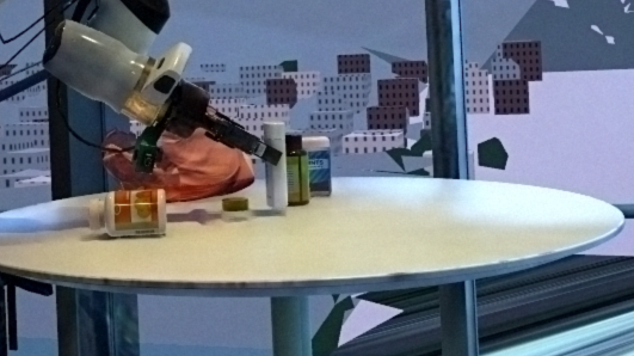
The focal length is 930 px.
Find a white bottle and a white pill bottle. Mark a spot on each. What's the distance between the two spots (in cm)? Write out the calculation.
White bottle: pixel (274, 189), depth ≈ 131.1 cm
White pill bottle: pixel (125, 212), depth ≈ 116.2 cm
Difference in the image plane ≈ 18.7 cm
Depth difference = 131.1 - 116.2 = 14.9 cm
Distance = √(difference in the image plane² + depth difference²) = √(18.7² + 14.9²) = 23.9 cm
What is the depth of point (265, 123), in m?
1.322
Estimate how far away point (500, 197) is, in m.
1.406
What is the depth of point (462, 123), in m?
2.288
